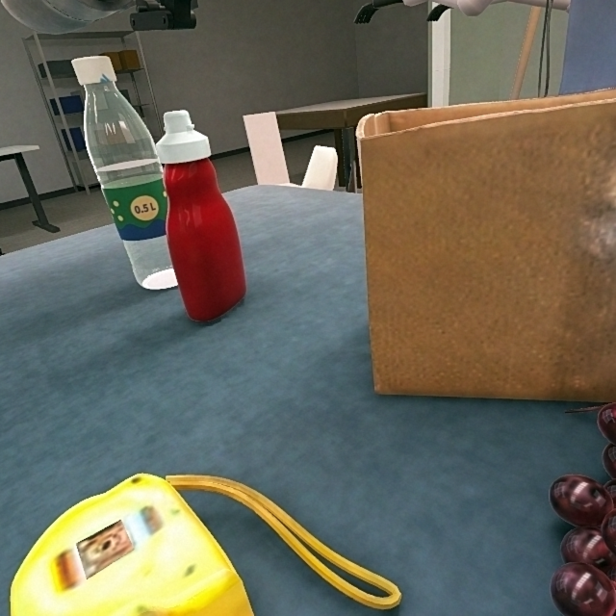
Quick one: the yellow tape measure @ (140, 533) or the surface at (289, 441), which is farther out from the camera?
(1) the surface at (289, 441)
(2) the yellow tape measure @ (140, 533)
(1) the surface at (289, 441)
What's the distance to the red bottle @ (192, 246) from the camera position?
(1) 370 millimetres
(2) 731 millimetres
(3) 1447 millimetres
(1) 370 millimetres
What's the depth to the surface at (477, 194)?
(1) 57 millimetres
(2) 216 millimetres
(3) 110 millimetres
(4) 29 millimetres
(2) 216 millimetres
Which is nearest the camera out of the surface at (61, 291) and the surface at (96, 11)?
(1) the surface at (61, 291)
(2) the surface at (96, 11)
(2) the surface at (96, 11)
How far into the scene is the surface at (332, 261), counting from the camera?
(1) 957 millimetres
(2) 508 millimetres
(2) 508 millimetres
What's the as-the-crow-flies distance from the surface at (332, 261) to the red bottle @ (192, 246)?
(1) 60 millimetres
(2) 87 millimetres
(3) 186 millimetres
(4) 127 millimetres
(3) 186 millimetres
